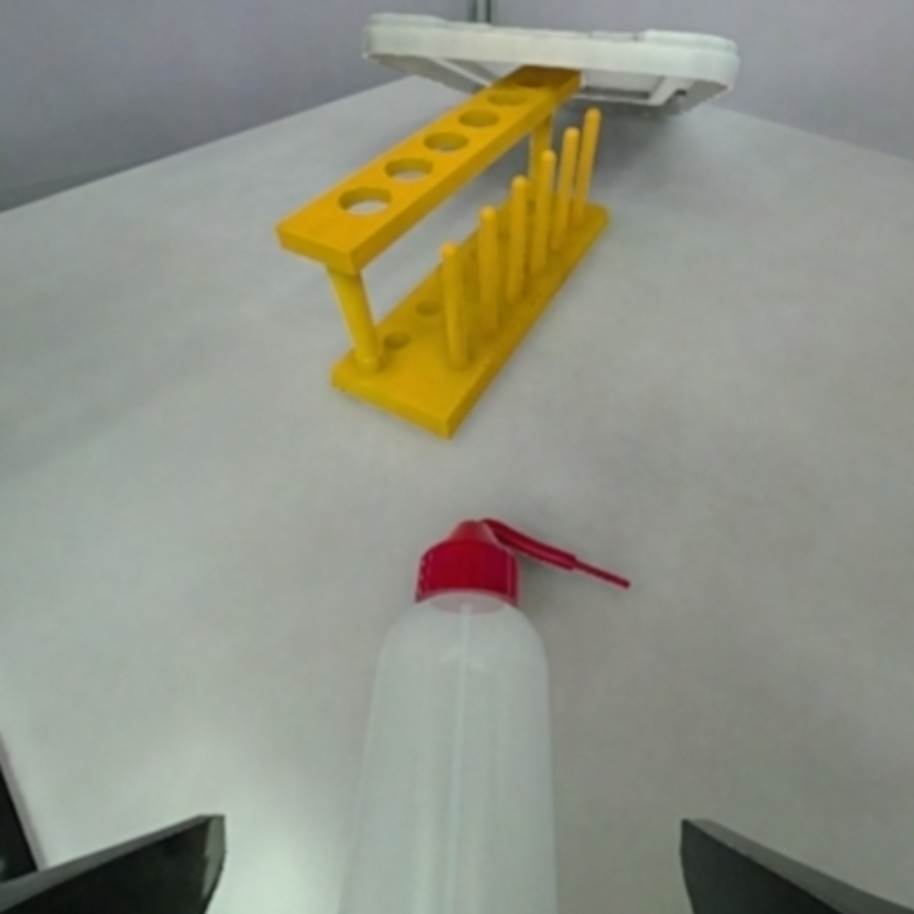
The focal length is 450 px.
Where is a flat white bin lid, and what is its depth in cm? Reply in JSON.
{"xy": [687, 72], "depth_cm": 22.7}
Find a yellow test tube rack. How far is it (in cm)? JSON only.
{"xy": [476, 327], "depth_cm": 25.8}
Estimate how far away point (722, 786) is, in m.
0.15
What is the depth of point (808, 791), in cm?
14.7
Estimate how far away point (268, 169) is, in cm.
40.1
